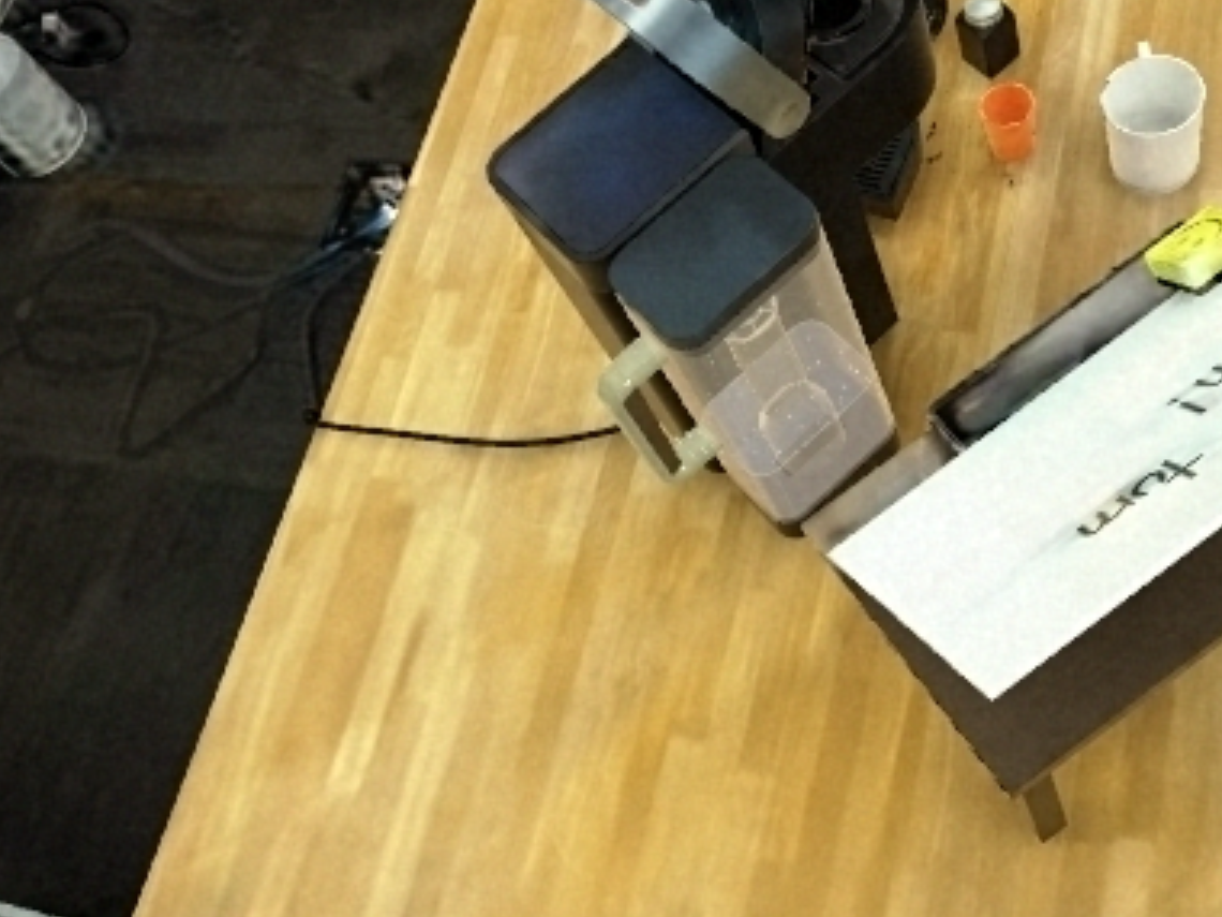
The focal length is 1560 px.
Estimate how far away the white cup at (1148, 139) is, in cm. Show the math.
Real size ~ 10.1 cm
Edges: (1143, 192), (1157, 55)
Size in pixels = sqrt((1157 - 1143)**2 + (192 - 55)**2) = 138 px
Distance = focal length * real size / size in pixels = 1560 * 10.1 / 138 = 114.2 cm
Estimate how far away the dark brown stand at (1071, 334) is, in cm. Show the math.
Real size ~ 16.0 cm
Edges: (939, 433), (1153, 274)
Size in pixels = sqrt((1153 - 939)**2 + (433 - 274)**2) = 267 px
Distance = focal length * real size / size in pixels = 1560 * 16.0 / 267 = 93.5 cm
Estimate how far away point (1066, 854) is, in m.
0.988
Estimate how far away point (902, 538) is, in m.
0.837
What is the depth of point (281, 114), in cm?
253.0
